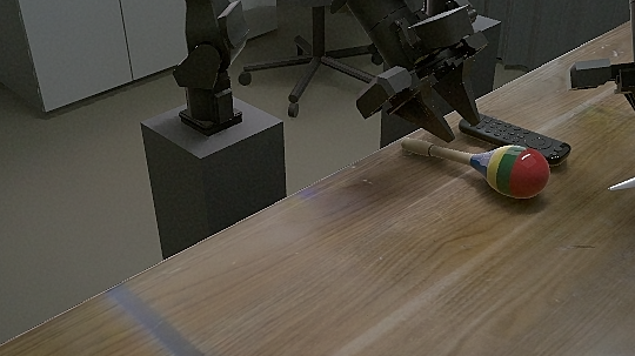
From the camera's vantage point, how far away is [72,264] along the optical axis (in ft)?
7.003

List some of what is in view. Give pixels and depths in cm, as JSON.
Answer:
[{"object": "maraca", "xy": [514, 167], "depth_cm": 81.5}]

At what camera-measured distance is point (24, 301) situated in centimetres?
200.2

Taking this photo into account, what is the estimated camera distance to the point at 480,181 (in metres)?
0.879

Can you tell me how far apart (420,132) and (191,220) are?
1.091ft

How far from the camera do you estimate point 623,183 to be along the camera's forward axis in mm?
795

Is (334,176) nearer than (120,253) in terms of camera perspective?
Yes

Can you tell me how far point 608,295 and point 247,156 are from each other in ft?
1.587

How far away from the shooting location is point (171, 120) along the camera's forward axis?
1026 mm

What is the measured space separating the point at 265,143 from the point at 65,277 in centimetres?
129.7

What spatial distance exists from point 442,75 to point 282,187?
0.293 meters

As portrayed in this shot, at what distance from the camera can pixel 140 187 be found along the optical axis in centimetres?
248.2

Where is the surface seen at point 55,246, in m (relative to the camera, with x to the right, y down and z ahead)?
(-0.789, 0.205, 2.212)

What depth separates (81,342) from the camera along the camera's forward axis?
66.1 cm

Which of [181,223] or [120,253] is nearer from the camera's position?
[181,223]

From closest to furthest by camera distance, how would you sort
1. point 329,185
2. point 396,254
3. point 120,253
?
point 396,254
point 329,185
point 120,253

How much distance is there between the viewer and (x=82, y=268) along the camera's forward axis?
2.120 m

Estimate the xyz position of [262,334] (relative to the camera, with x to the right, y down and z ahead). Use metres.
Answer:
(-0.049, 0.141, 0.669)
